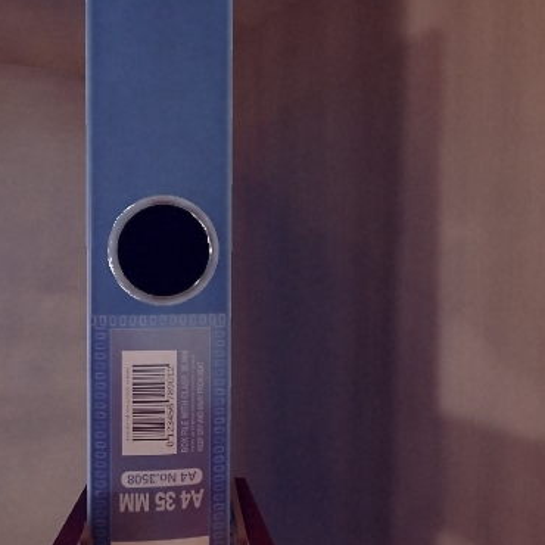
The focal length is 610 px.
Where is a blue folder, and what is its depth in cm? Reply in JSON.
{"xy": [164, 451], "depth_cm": 15.9}
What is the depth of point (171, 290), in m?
0.16
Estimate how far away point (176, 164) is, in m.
0.16
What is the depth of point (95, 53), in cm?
15.5
